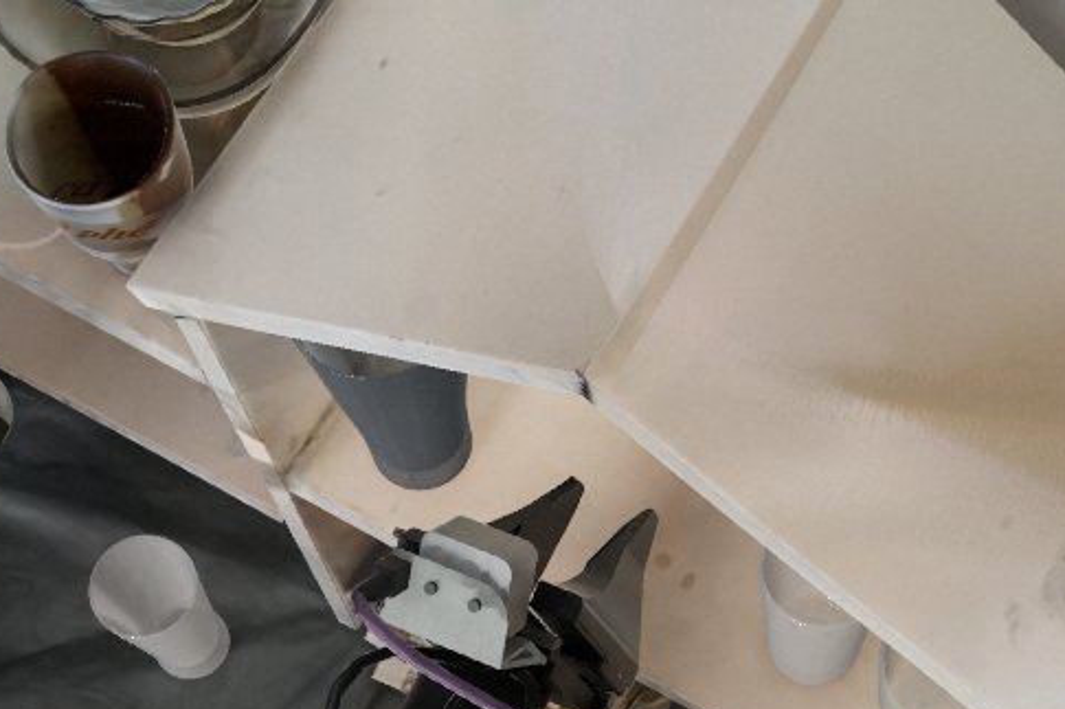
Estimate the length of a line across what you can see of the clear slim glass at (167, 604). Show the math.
True size ~ 5.5 cm
Edges: (114, 634), (201, 587)
Size in the image = sqrt((201 - 114)**2 + (634 - 587)**2) = 99 px
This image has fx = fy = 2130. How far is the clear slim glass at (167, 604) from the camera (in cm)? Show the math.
Distance = focal length * true size / size in the image = 2130 * 5.5 / 99 = 118.3 cm
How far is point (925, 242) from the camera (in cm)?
79.3
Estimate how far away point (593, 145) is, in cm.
79.3
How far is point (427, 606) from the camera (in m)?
0.85
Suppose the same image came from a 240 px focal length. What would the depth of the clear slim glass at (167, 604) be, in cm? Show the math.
Distance = focal length * true size / size in the image = 240 * 5.5 / 99 = 13.3 cm
